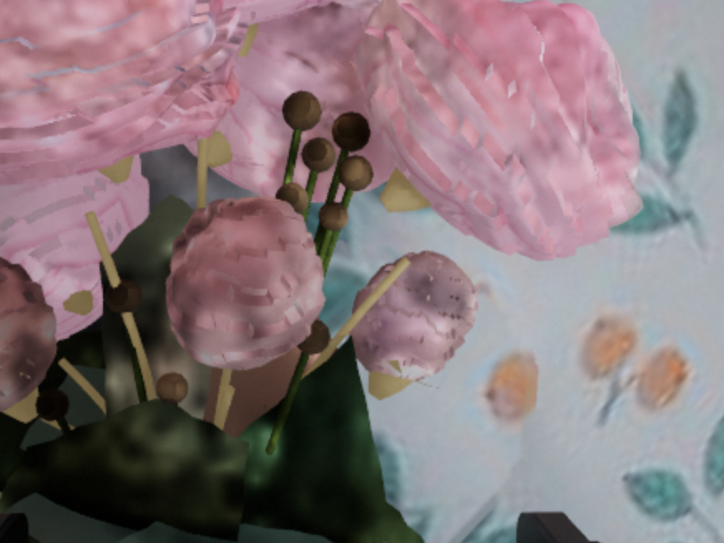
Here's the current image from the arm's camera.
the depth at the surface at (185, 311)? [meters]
0.128 m.
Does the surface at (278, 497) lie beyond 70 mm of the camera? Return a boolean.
True
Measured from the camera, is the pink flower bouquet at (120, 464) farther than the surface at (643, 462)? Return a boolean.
False
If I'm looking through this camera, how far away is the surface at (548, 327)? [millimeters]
278 mm.
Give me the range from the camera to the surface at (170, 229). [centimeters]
15.9 cm.
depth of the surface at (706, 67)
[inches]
11.2 in.
